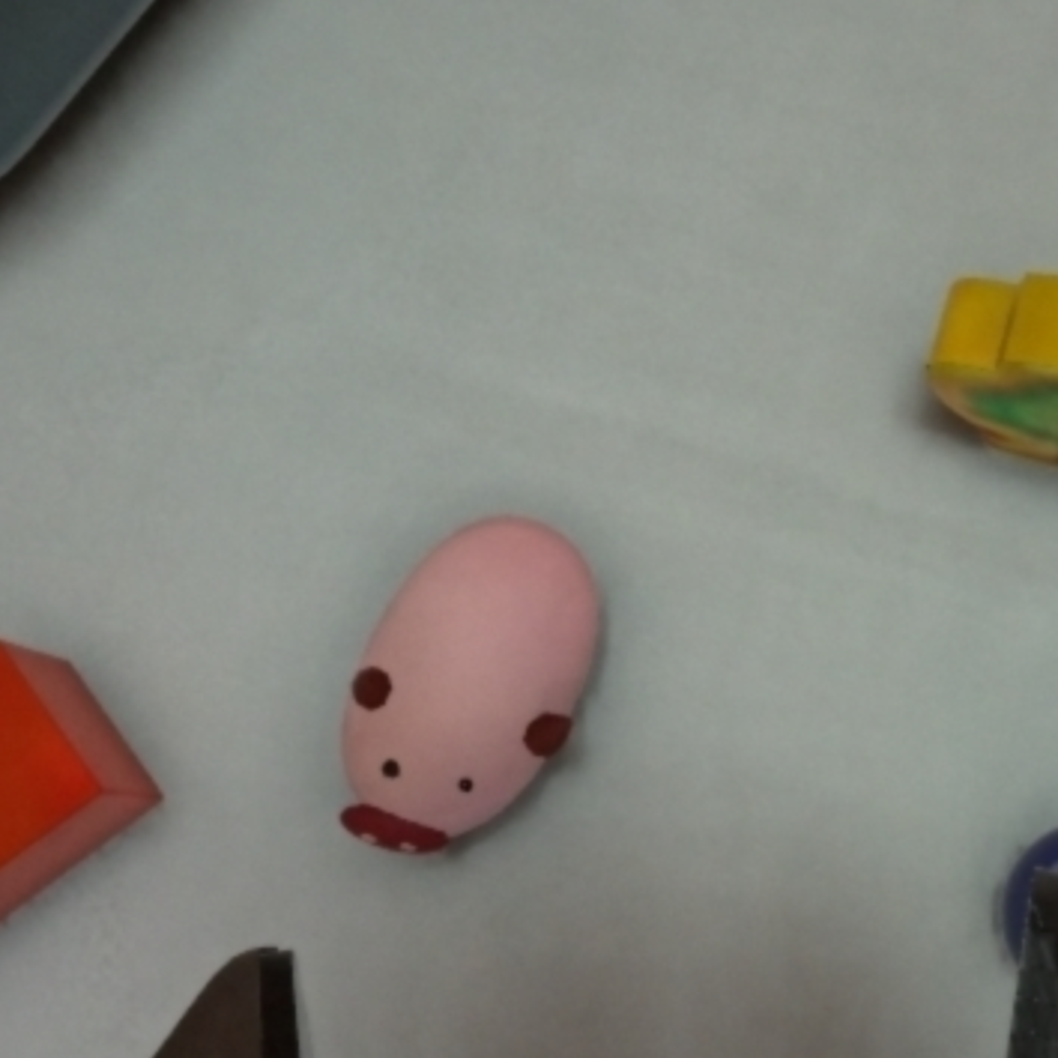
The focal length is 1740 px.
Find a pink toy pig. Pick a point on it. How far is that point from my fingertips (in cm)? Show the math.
Where the fingertips would meet: pixel (660, 962), depth ≈ 13.8 cm
Pink toy pig: pixel (434, 736), depth ≈ 25.9 cm
Forward = object depth - fingertip depth = 25.9 - 13.8 = 12.1 cm
Right of the fingertips ≈ -3.7 cm
Down from the fingertips ≈ -0.6 cm
Straight-line distance = √(forward² + right² + down²) = √(12.1² + (-3.7)² + (-0.6)²) = 12.7 cm
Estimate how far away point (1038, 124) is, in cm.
30.6
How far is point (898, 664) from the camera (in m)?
0.290
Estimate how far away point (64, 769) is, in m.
0.259
